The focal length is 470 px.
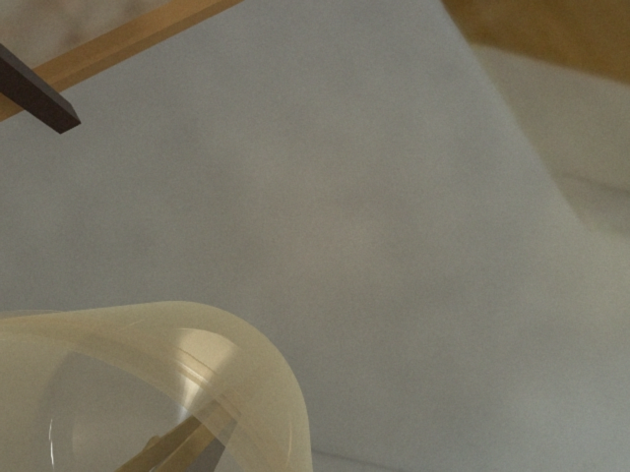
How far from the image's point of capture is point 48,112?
73.3 centimetres

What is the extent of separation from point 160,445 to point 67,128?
802 mm

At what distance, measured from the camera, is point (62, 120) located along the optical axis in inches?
30.29

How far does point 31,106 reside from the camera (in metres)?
0.699

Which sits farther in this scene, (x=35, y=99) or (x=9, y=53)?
(x=35, y=99)

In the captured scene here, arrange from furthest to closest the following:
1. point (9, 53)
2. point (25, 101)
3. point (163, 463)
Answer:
1. point (25, 101)
2. point (9, 53)
3. point (163, 463)

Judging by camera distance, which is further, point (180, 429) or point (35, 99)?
point (35, 99)

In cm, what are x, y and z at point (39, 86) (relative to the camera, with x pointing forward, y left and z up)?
(68.4, 40.1, 21.9)

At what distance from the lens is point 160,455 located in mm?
131

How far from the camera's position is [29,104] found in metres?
0.693

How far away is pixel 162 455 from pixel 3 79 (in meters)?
0.670

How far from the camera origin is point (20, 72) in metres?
0.629

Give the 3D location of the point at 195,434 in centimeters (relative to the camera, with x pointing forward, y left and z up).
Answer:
(13.1, 3.3, -5.5)

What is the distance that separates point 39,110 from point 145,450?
29.24 inches

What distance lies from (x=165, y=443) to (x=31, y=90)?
700mm

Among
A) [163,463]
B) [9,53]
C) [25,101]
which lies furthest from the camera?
[25,101]

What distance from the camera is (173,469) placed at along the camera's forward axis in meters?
0.122

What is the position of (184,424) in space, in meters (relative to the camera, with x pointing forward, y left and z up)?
(0.140, 0.039, -0.056)

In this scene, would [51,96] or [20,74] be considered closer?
[20,74]

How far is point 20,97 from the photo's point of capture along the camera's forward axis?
67.0 cm

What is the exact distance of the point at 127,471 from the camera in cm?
12.1

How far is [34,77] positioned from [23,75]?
0.054 m
